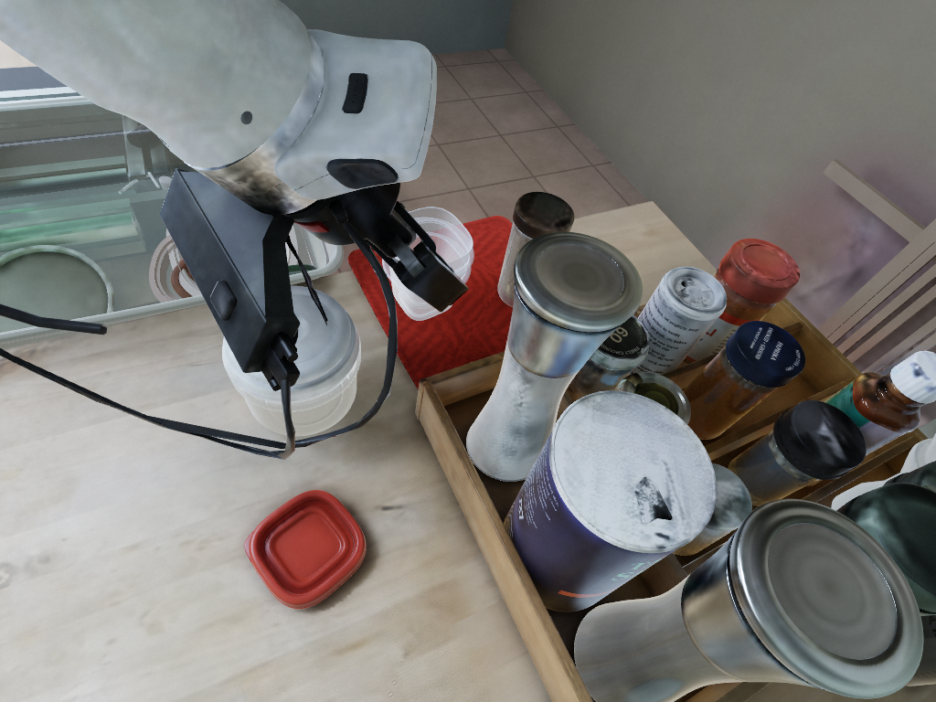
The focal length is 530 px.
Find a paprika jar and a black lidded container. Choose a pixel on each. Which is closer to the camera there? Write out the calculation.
Paprika jar: pixel (730, 391), depth ≈ 38.8 cm
Black lidded container: pixel (805, 439), depth ≈ 34.5 cm
Comparison: 34.5 < 38.8
Closer to the camera: black lidded container
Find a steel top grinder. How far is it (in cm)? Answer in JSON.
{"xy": [867, 636], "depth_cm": 17.8}
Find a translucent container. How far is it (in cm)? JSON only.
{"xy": [320, 413], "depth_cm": 38.2}
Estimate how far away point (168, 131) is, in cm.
22.7
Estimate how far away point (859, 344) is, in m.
1.575
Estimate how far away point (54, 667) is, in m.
0.304
